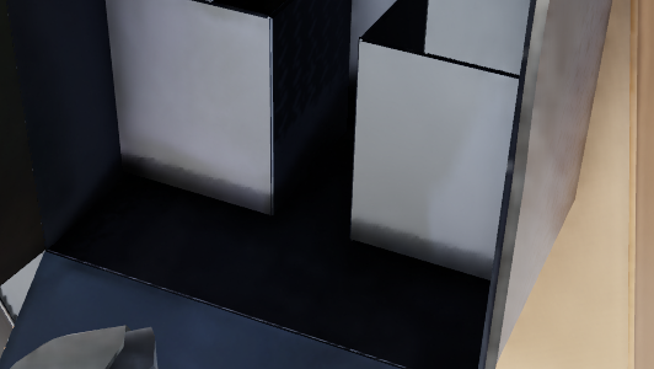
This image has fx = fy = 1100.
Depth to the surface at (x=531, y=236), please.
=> 20.2 cm
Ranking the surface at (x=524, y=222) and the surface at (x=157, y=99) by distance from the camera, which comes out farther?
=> the surface at (x=157, y=99)
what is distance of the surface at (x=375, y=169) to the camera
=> 21.6 cm
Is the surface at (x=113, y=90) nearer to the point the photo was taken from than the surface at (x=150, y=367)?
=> no
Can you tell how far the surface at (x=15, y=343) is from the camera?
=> 22.3 cm
